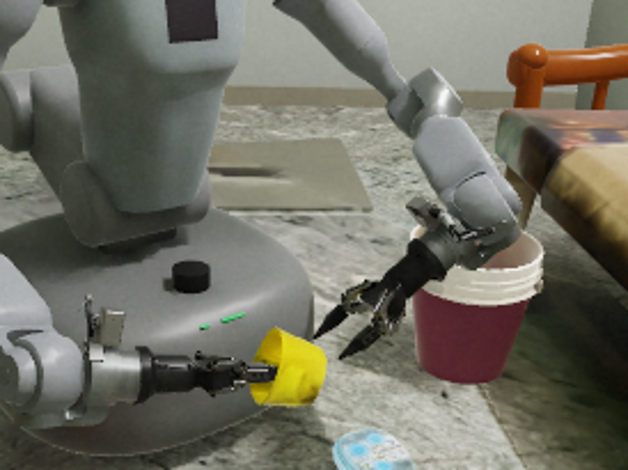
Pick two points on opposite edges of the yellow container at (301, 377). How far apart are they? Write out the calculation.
True span ≈ 9.4 cm
Opposite edges: (273, 405), (302, 339)
Span in the image = √((302 − 273)² + (405 − 339)²) = 72 px
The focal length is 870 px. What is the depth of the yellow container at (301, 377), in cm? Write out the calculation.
Depth = focal length × true span ÷ span in the image = 870 × 9.4 ÷ 72 = 113.6 cm
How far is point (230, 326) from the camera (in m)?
1.338
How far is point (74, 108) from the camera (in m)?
1.490
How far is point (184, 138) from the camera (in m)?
1.300
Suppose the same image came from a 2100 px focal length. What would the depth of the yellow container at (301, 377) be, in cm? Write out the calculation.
Depth = focal length × true span ÷ span in the image = 2100 × 9.4 ÷ 72 = 274.2 cm
